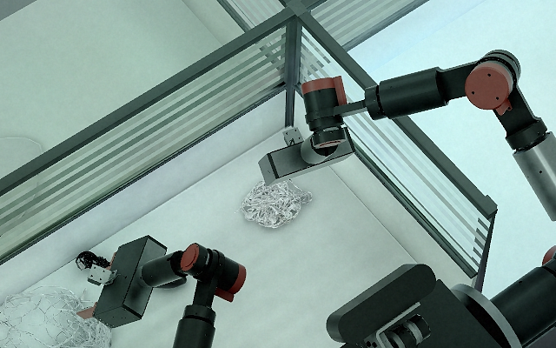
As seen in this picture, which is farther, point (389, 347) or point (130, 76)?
point (130, 76)

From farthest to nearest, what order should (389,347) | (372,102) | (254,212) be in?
(254,212)
(372,102)
(389,347)

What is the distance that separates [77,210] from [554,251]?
0.84 metres

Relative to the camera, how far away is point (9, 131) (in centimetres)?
313.6

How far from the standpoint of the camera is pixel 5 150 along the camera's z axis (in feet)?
10.04

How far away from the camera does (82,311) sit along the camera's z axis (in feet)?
9.38

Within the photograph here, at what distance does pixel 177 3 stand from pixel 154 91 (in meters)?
0.57

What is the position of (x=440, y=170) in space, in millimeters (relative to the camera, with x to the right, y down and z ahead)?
(262, -6, 2718)

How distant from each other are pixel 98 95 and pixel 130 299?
0.57 meters

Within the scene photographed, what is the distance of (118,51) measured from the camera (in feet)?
10.62

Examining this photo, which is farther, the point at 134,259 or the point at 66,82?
the point at 66,82

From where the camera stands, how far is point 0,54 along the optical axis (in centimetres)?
322.7

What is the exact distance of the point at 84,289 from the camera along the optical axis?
296.6cm

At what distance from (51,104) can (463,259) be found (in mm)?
852

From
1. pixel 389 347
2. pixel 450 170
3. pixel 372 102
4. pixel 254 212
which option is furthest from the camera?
pixel 254 212

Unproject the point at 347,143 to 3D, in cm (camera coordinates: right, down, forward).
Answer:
(11.2, -4.9, 269.5)

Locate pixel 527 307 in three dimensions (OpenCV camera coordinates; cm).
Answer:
(36.0, 19.2, 242.4)

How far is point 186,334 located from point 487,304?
50.1cm

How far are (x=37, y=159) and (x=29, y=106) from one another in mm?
487

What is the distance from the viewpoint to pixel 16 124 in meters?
3.15

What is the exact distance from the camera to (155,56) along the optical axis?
3.23 metres

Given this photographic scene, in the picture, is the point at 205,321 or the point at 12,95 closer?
the point at 205,321

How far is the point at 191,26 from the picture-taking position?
10.731 feet
